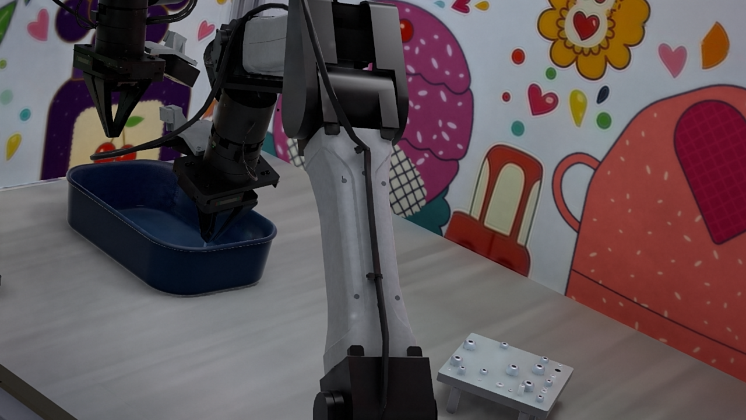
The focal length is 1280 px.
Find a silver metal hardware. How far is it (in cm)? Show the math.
Pixel: (484, 370)
Edges: (441, 367), (556, 401)
Apparent size = sqrt((556 - 441)**2 + (401 - 367)**2) = 120 px
Real size ~ 11.5 cm
Depth = focal length * real size / apparent size = 1280 * 11.5 / 120 = 122.7 cm
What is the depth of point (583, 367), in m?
1.415
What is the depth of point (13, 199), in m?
1.528
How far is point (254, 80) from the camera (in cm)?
130.9
